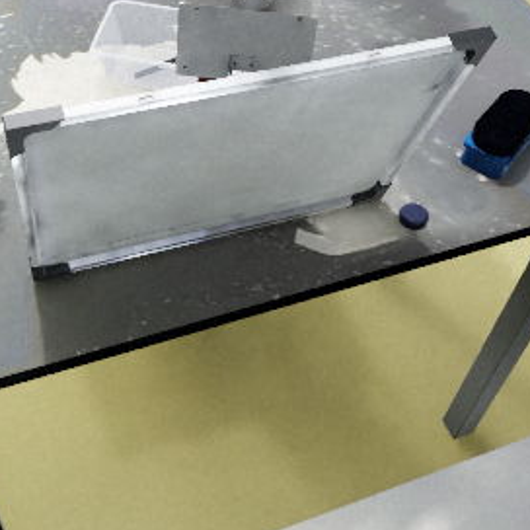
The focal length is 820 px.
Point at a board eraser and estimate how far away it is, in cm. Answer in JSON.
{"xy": [492, 145], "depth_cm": 94.2}
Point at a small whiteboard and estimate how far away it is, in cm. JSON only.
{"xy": [151, 180], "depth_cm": 73.2}
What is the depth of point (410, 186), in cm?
96.1
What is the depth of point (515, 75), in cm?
110.6
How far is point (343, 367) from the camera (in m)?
1.662
